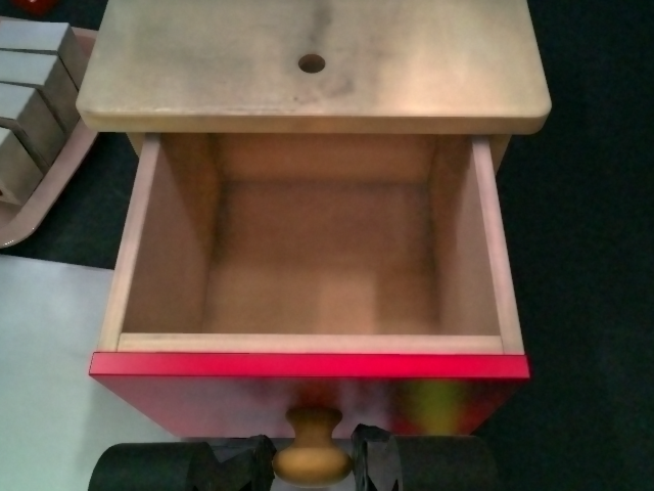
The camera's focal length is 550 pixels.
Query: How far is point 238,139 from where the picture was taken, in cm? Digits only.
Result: 25
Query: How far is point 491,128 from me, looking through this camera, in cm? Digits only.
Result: 17
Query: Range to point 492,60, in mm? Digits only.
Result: 181
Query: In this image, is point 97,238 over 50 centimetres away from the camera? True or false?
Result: false
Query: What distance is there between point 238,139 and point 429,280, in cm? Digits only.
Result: 11
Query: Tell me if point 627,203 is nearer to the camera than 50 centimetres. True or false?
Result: true
